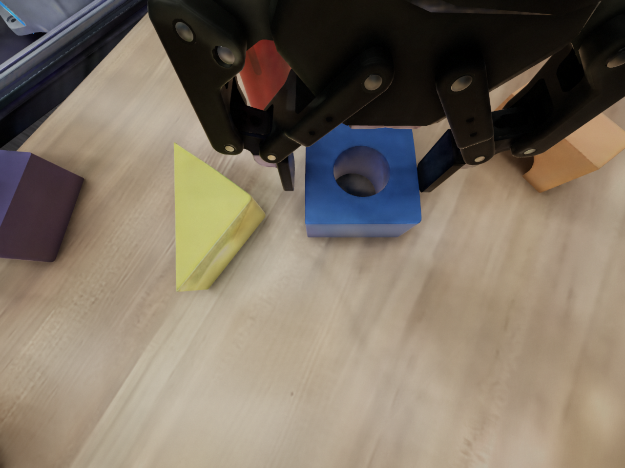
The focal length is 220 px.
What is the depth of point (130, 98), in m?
0.211
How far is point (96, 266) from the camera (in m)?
0.173
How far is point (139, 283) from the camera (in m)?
0.170
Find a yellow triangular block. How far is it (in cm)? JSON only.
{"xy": [229, 219], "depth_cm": 13.9}
